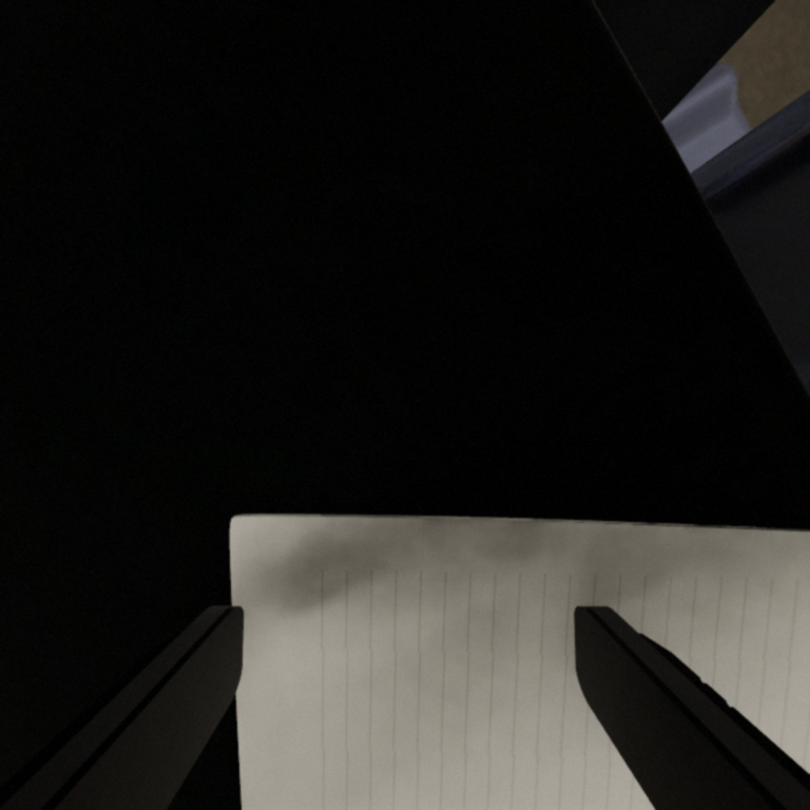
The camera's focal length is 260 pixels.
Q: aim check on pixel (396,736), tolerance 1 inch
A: No.
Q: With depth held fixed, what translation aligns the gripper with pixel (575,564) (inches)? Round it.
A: 2 inches to the right, then 0 inches up.
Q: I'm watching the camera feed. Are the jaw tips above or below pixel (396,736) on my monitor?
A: Above.
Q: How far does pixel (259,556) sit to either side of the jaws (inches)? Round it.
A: 2 inches to the left.
